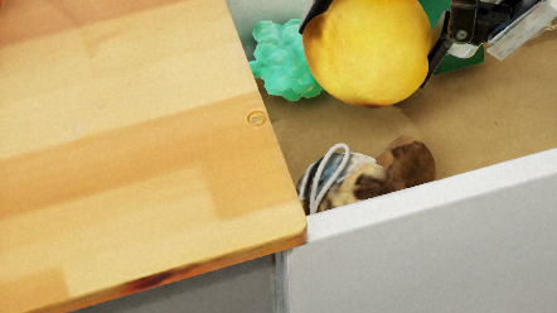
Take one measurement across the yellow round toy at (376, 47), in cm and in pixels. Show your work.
Real size ≈ 5.8 cm
Edge pixels: (328, 8), (420, 84)
Size in the image = sqrt((420 - 328)^2 + (84 - 8)^2) = 119 px
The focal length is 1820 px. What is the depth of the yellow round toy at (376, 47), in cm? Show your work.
Distance from the camera = focal length * real size / size in the image = 1820 * 5.8 / 119 = 88.7 cm
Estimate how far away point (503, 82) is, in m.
0.944
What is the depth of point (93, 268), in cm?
77.1
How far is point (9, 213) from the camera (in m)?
0.787
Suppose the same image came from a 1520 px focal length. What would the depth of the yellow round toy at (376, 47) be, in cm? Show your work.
Distance from the camera = focal length * real size / size in the image = 1520 * 5.8 / 119 = 74.1 cm
